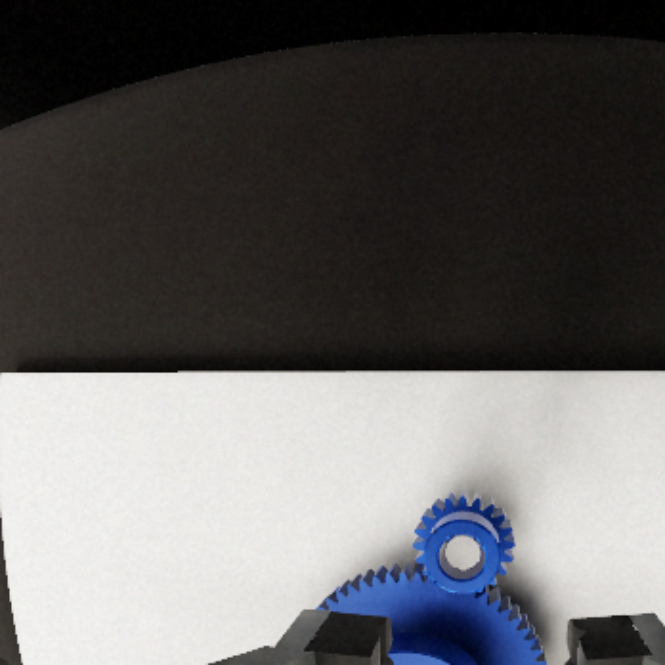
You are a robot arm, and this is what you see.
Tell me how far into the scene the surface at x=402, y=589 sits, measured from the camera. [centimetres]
11cm
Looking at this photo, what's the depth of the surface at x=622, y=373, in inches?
4in
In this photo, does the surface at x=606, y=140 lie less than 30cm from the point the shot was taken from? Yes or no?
yes
